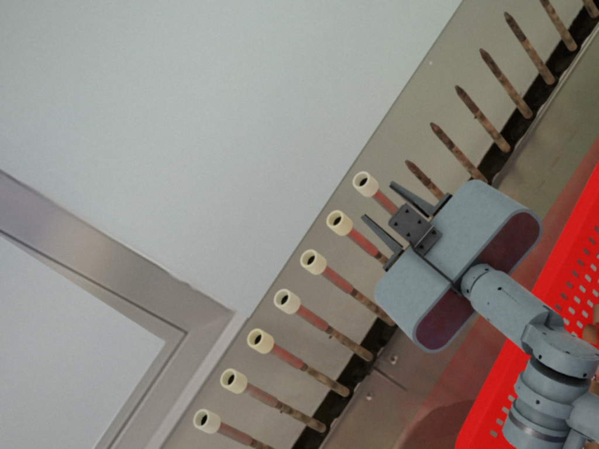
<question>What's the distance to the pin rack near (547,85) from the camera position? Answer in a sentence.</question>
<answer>The distance from the camera to the pin rack near (547,85) is 123.6 cm.</answer>
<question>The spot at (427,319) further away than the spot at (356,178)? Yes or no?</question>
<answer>No.</answer>
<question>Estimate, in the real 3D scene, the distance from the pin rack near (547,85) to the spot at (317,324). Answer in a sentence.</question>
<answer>The 3D distance between the pin rack near (547,85) and the spot at (317,324) comes to 42.3 cm.</answer>
